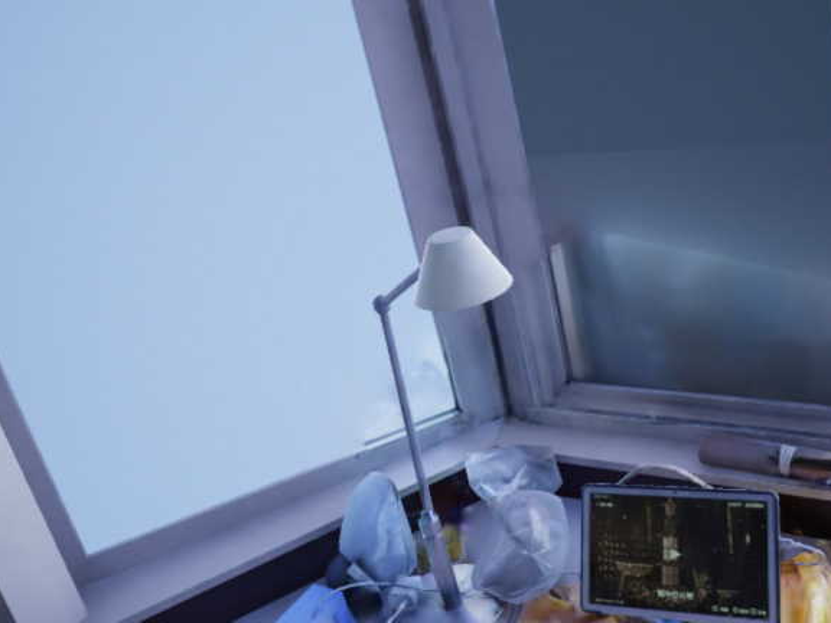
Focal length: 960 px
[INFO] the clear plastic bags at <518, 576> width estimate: 0.4 ft.
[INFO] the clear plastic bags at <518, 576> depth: 4.5 ft.
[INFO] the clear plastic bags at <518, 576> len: 0.6 ft.
